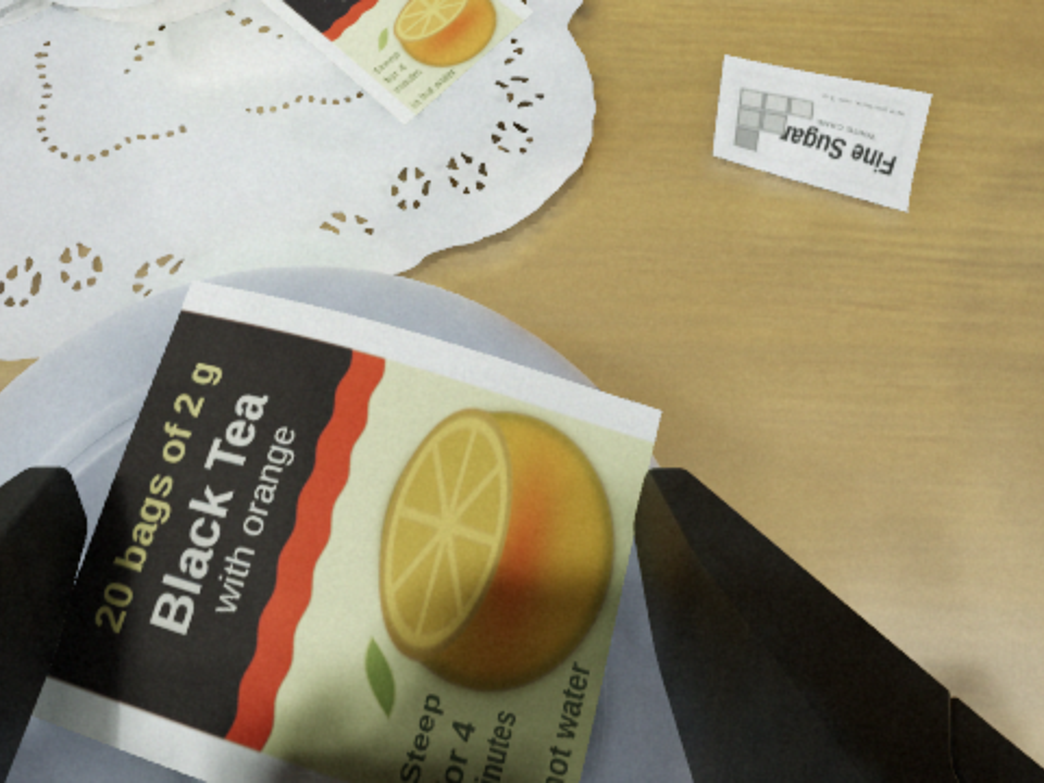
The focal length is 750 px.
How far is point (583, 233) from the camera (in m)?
0.20
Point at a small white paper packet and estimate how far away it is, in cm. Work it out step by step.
Location: (803, 107)
Edges: (718, 110), (917, 153)
Size in the image = √((917 − 718)² + (153 − 110)²) = 204 px
Physical size ≈ 5.6 cm
Depth = focal length × physical size ÷ size in the image = 750 × 5.6 ÷ 204 = 20.6 cm
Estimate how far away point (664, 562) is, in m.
0.08
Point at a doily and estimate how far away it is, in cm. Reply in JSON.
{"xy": [162, 9], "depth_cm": 22.0}
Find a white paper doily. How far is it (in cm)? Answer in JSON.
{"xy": [327, 153], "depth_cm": 20.7}
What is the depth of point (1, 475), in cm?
11.5
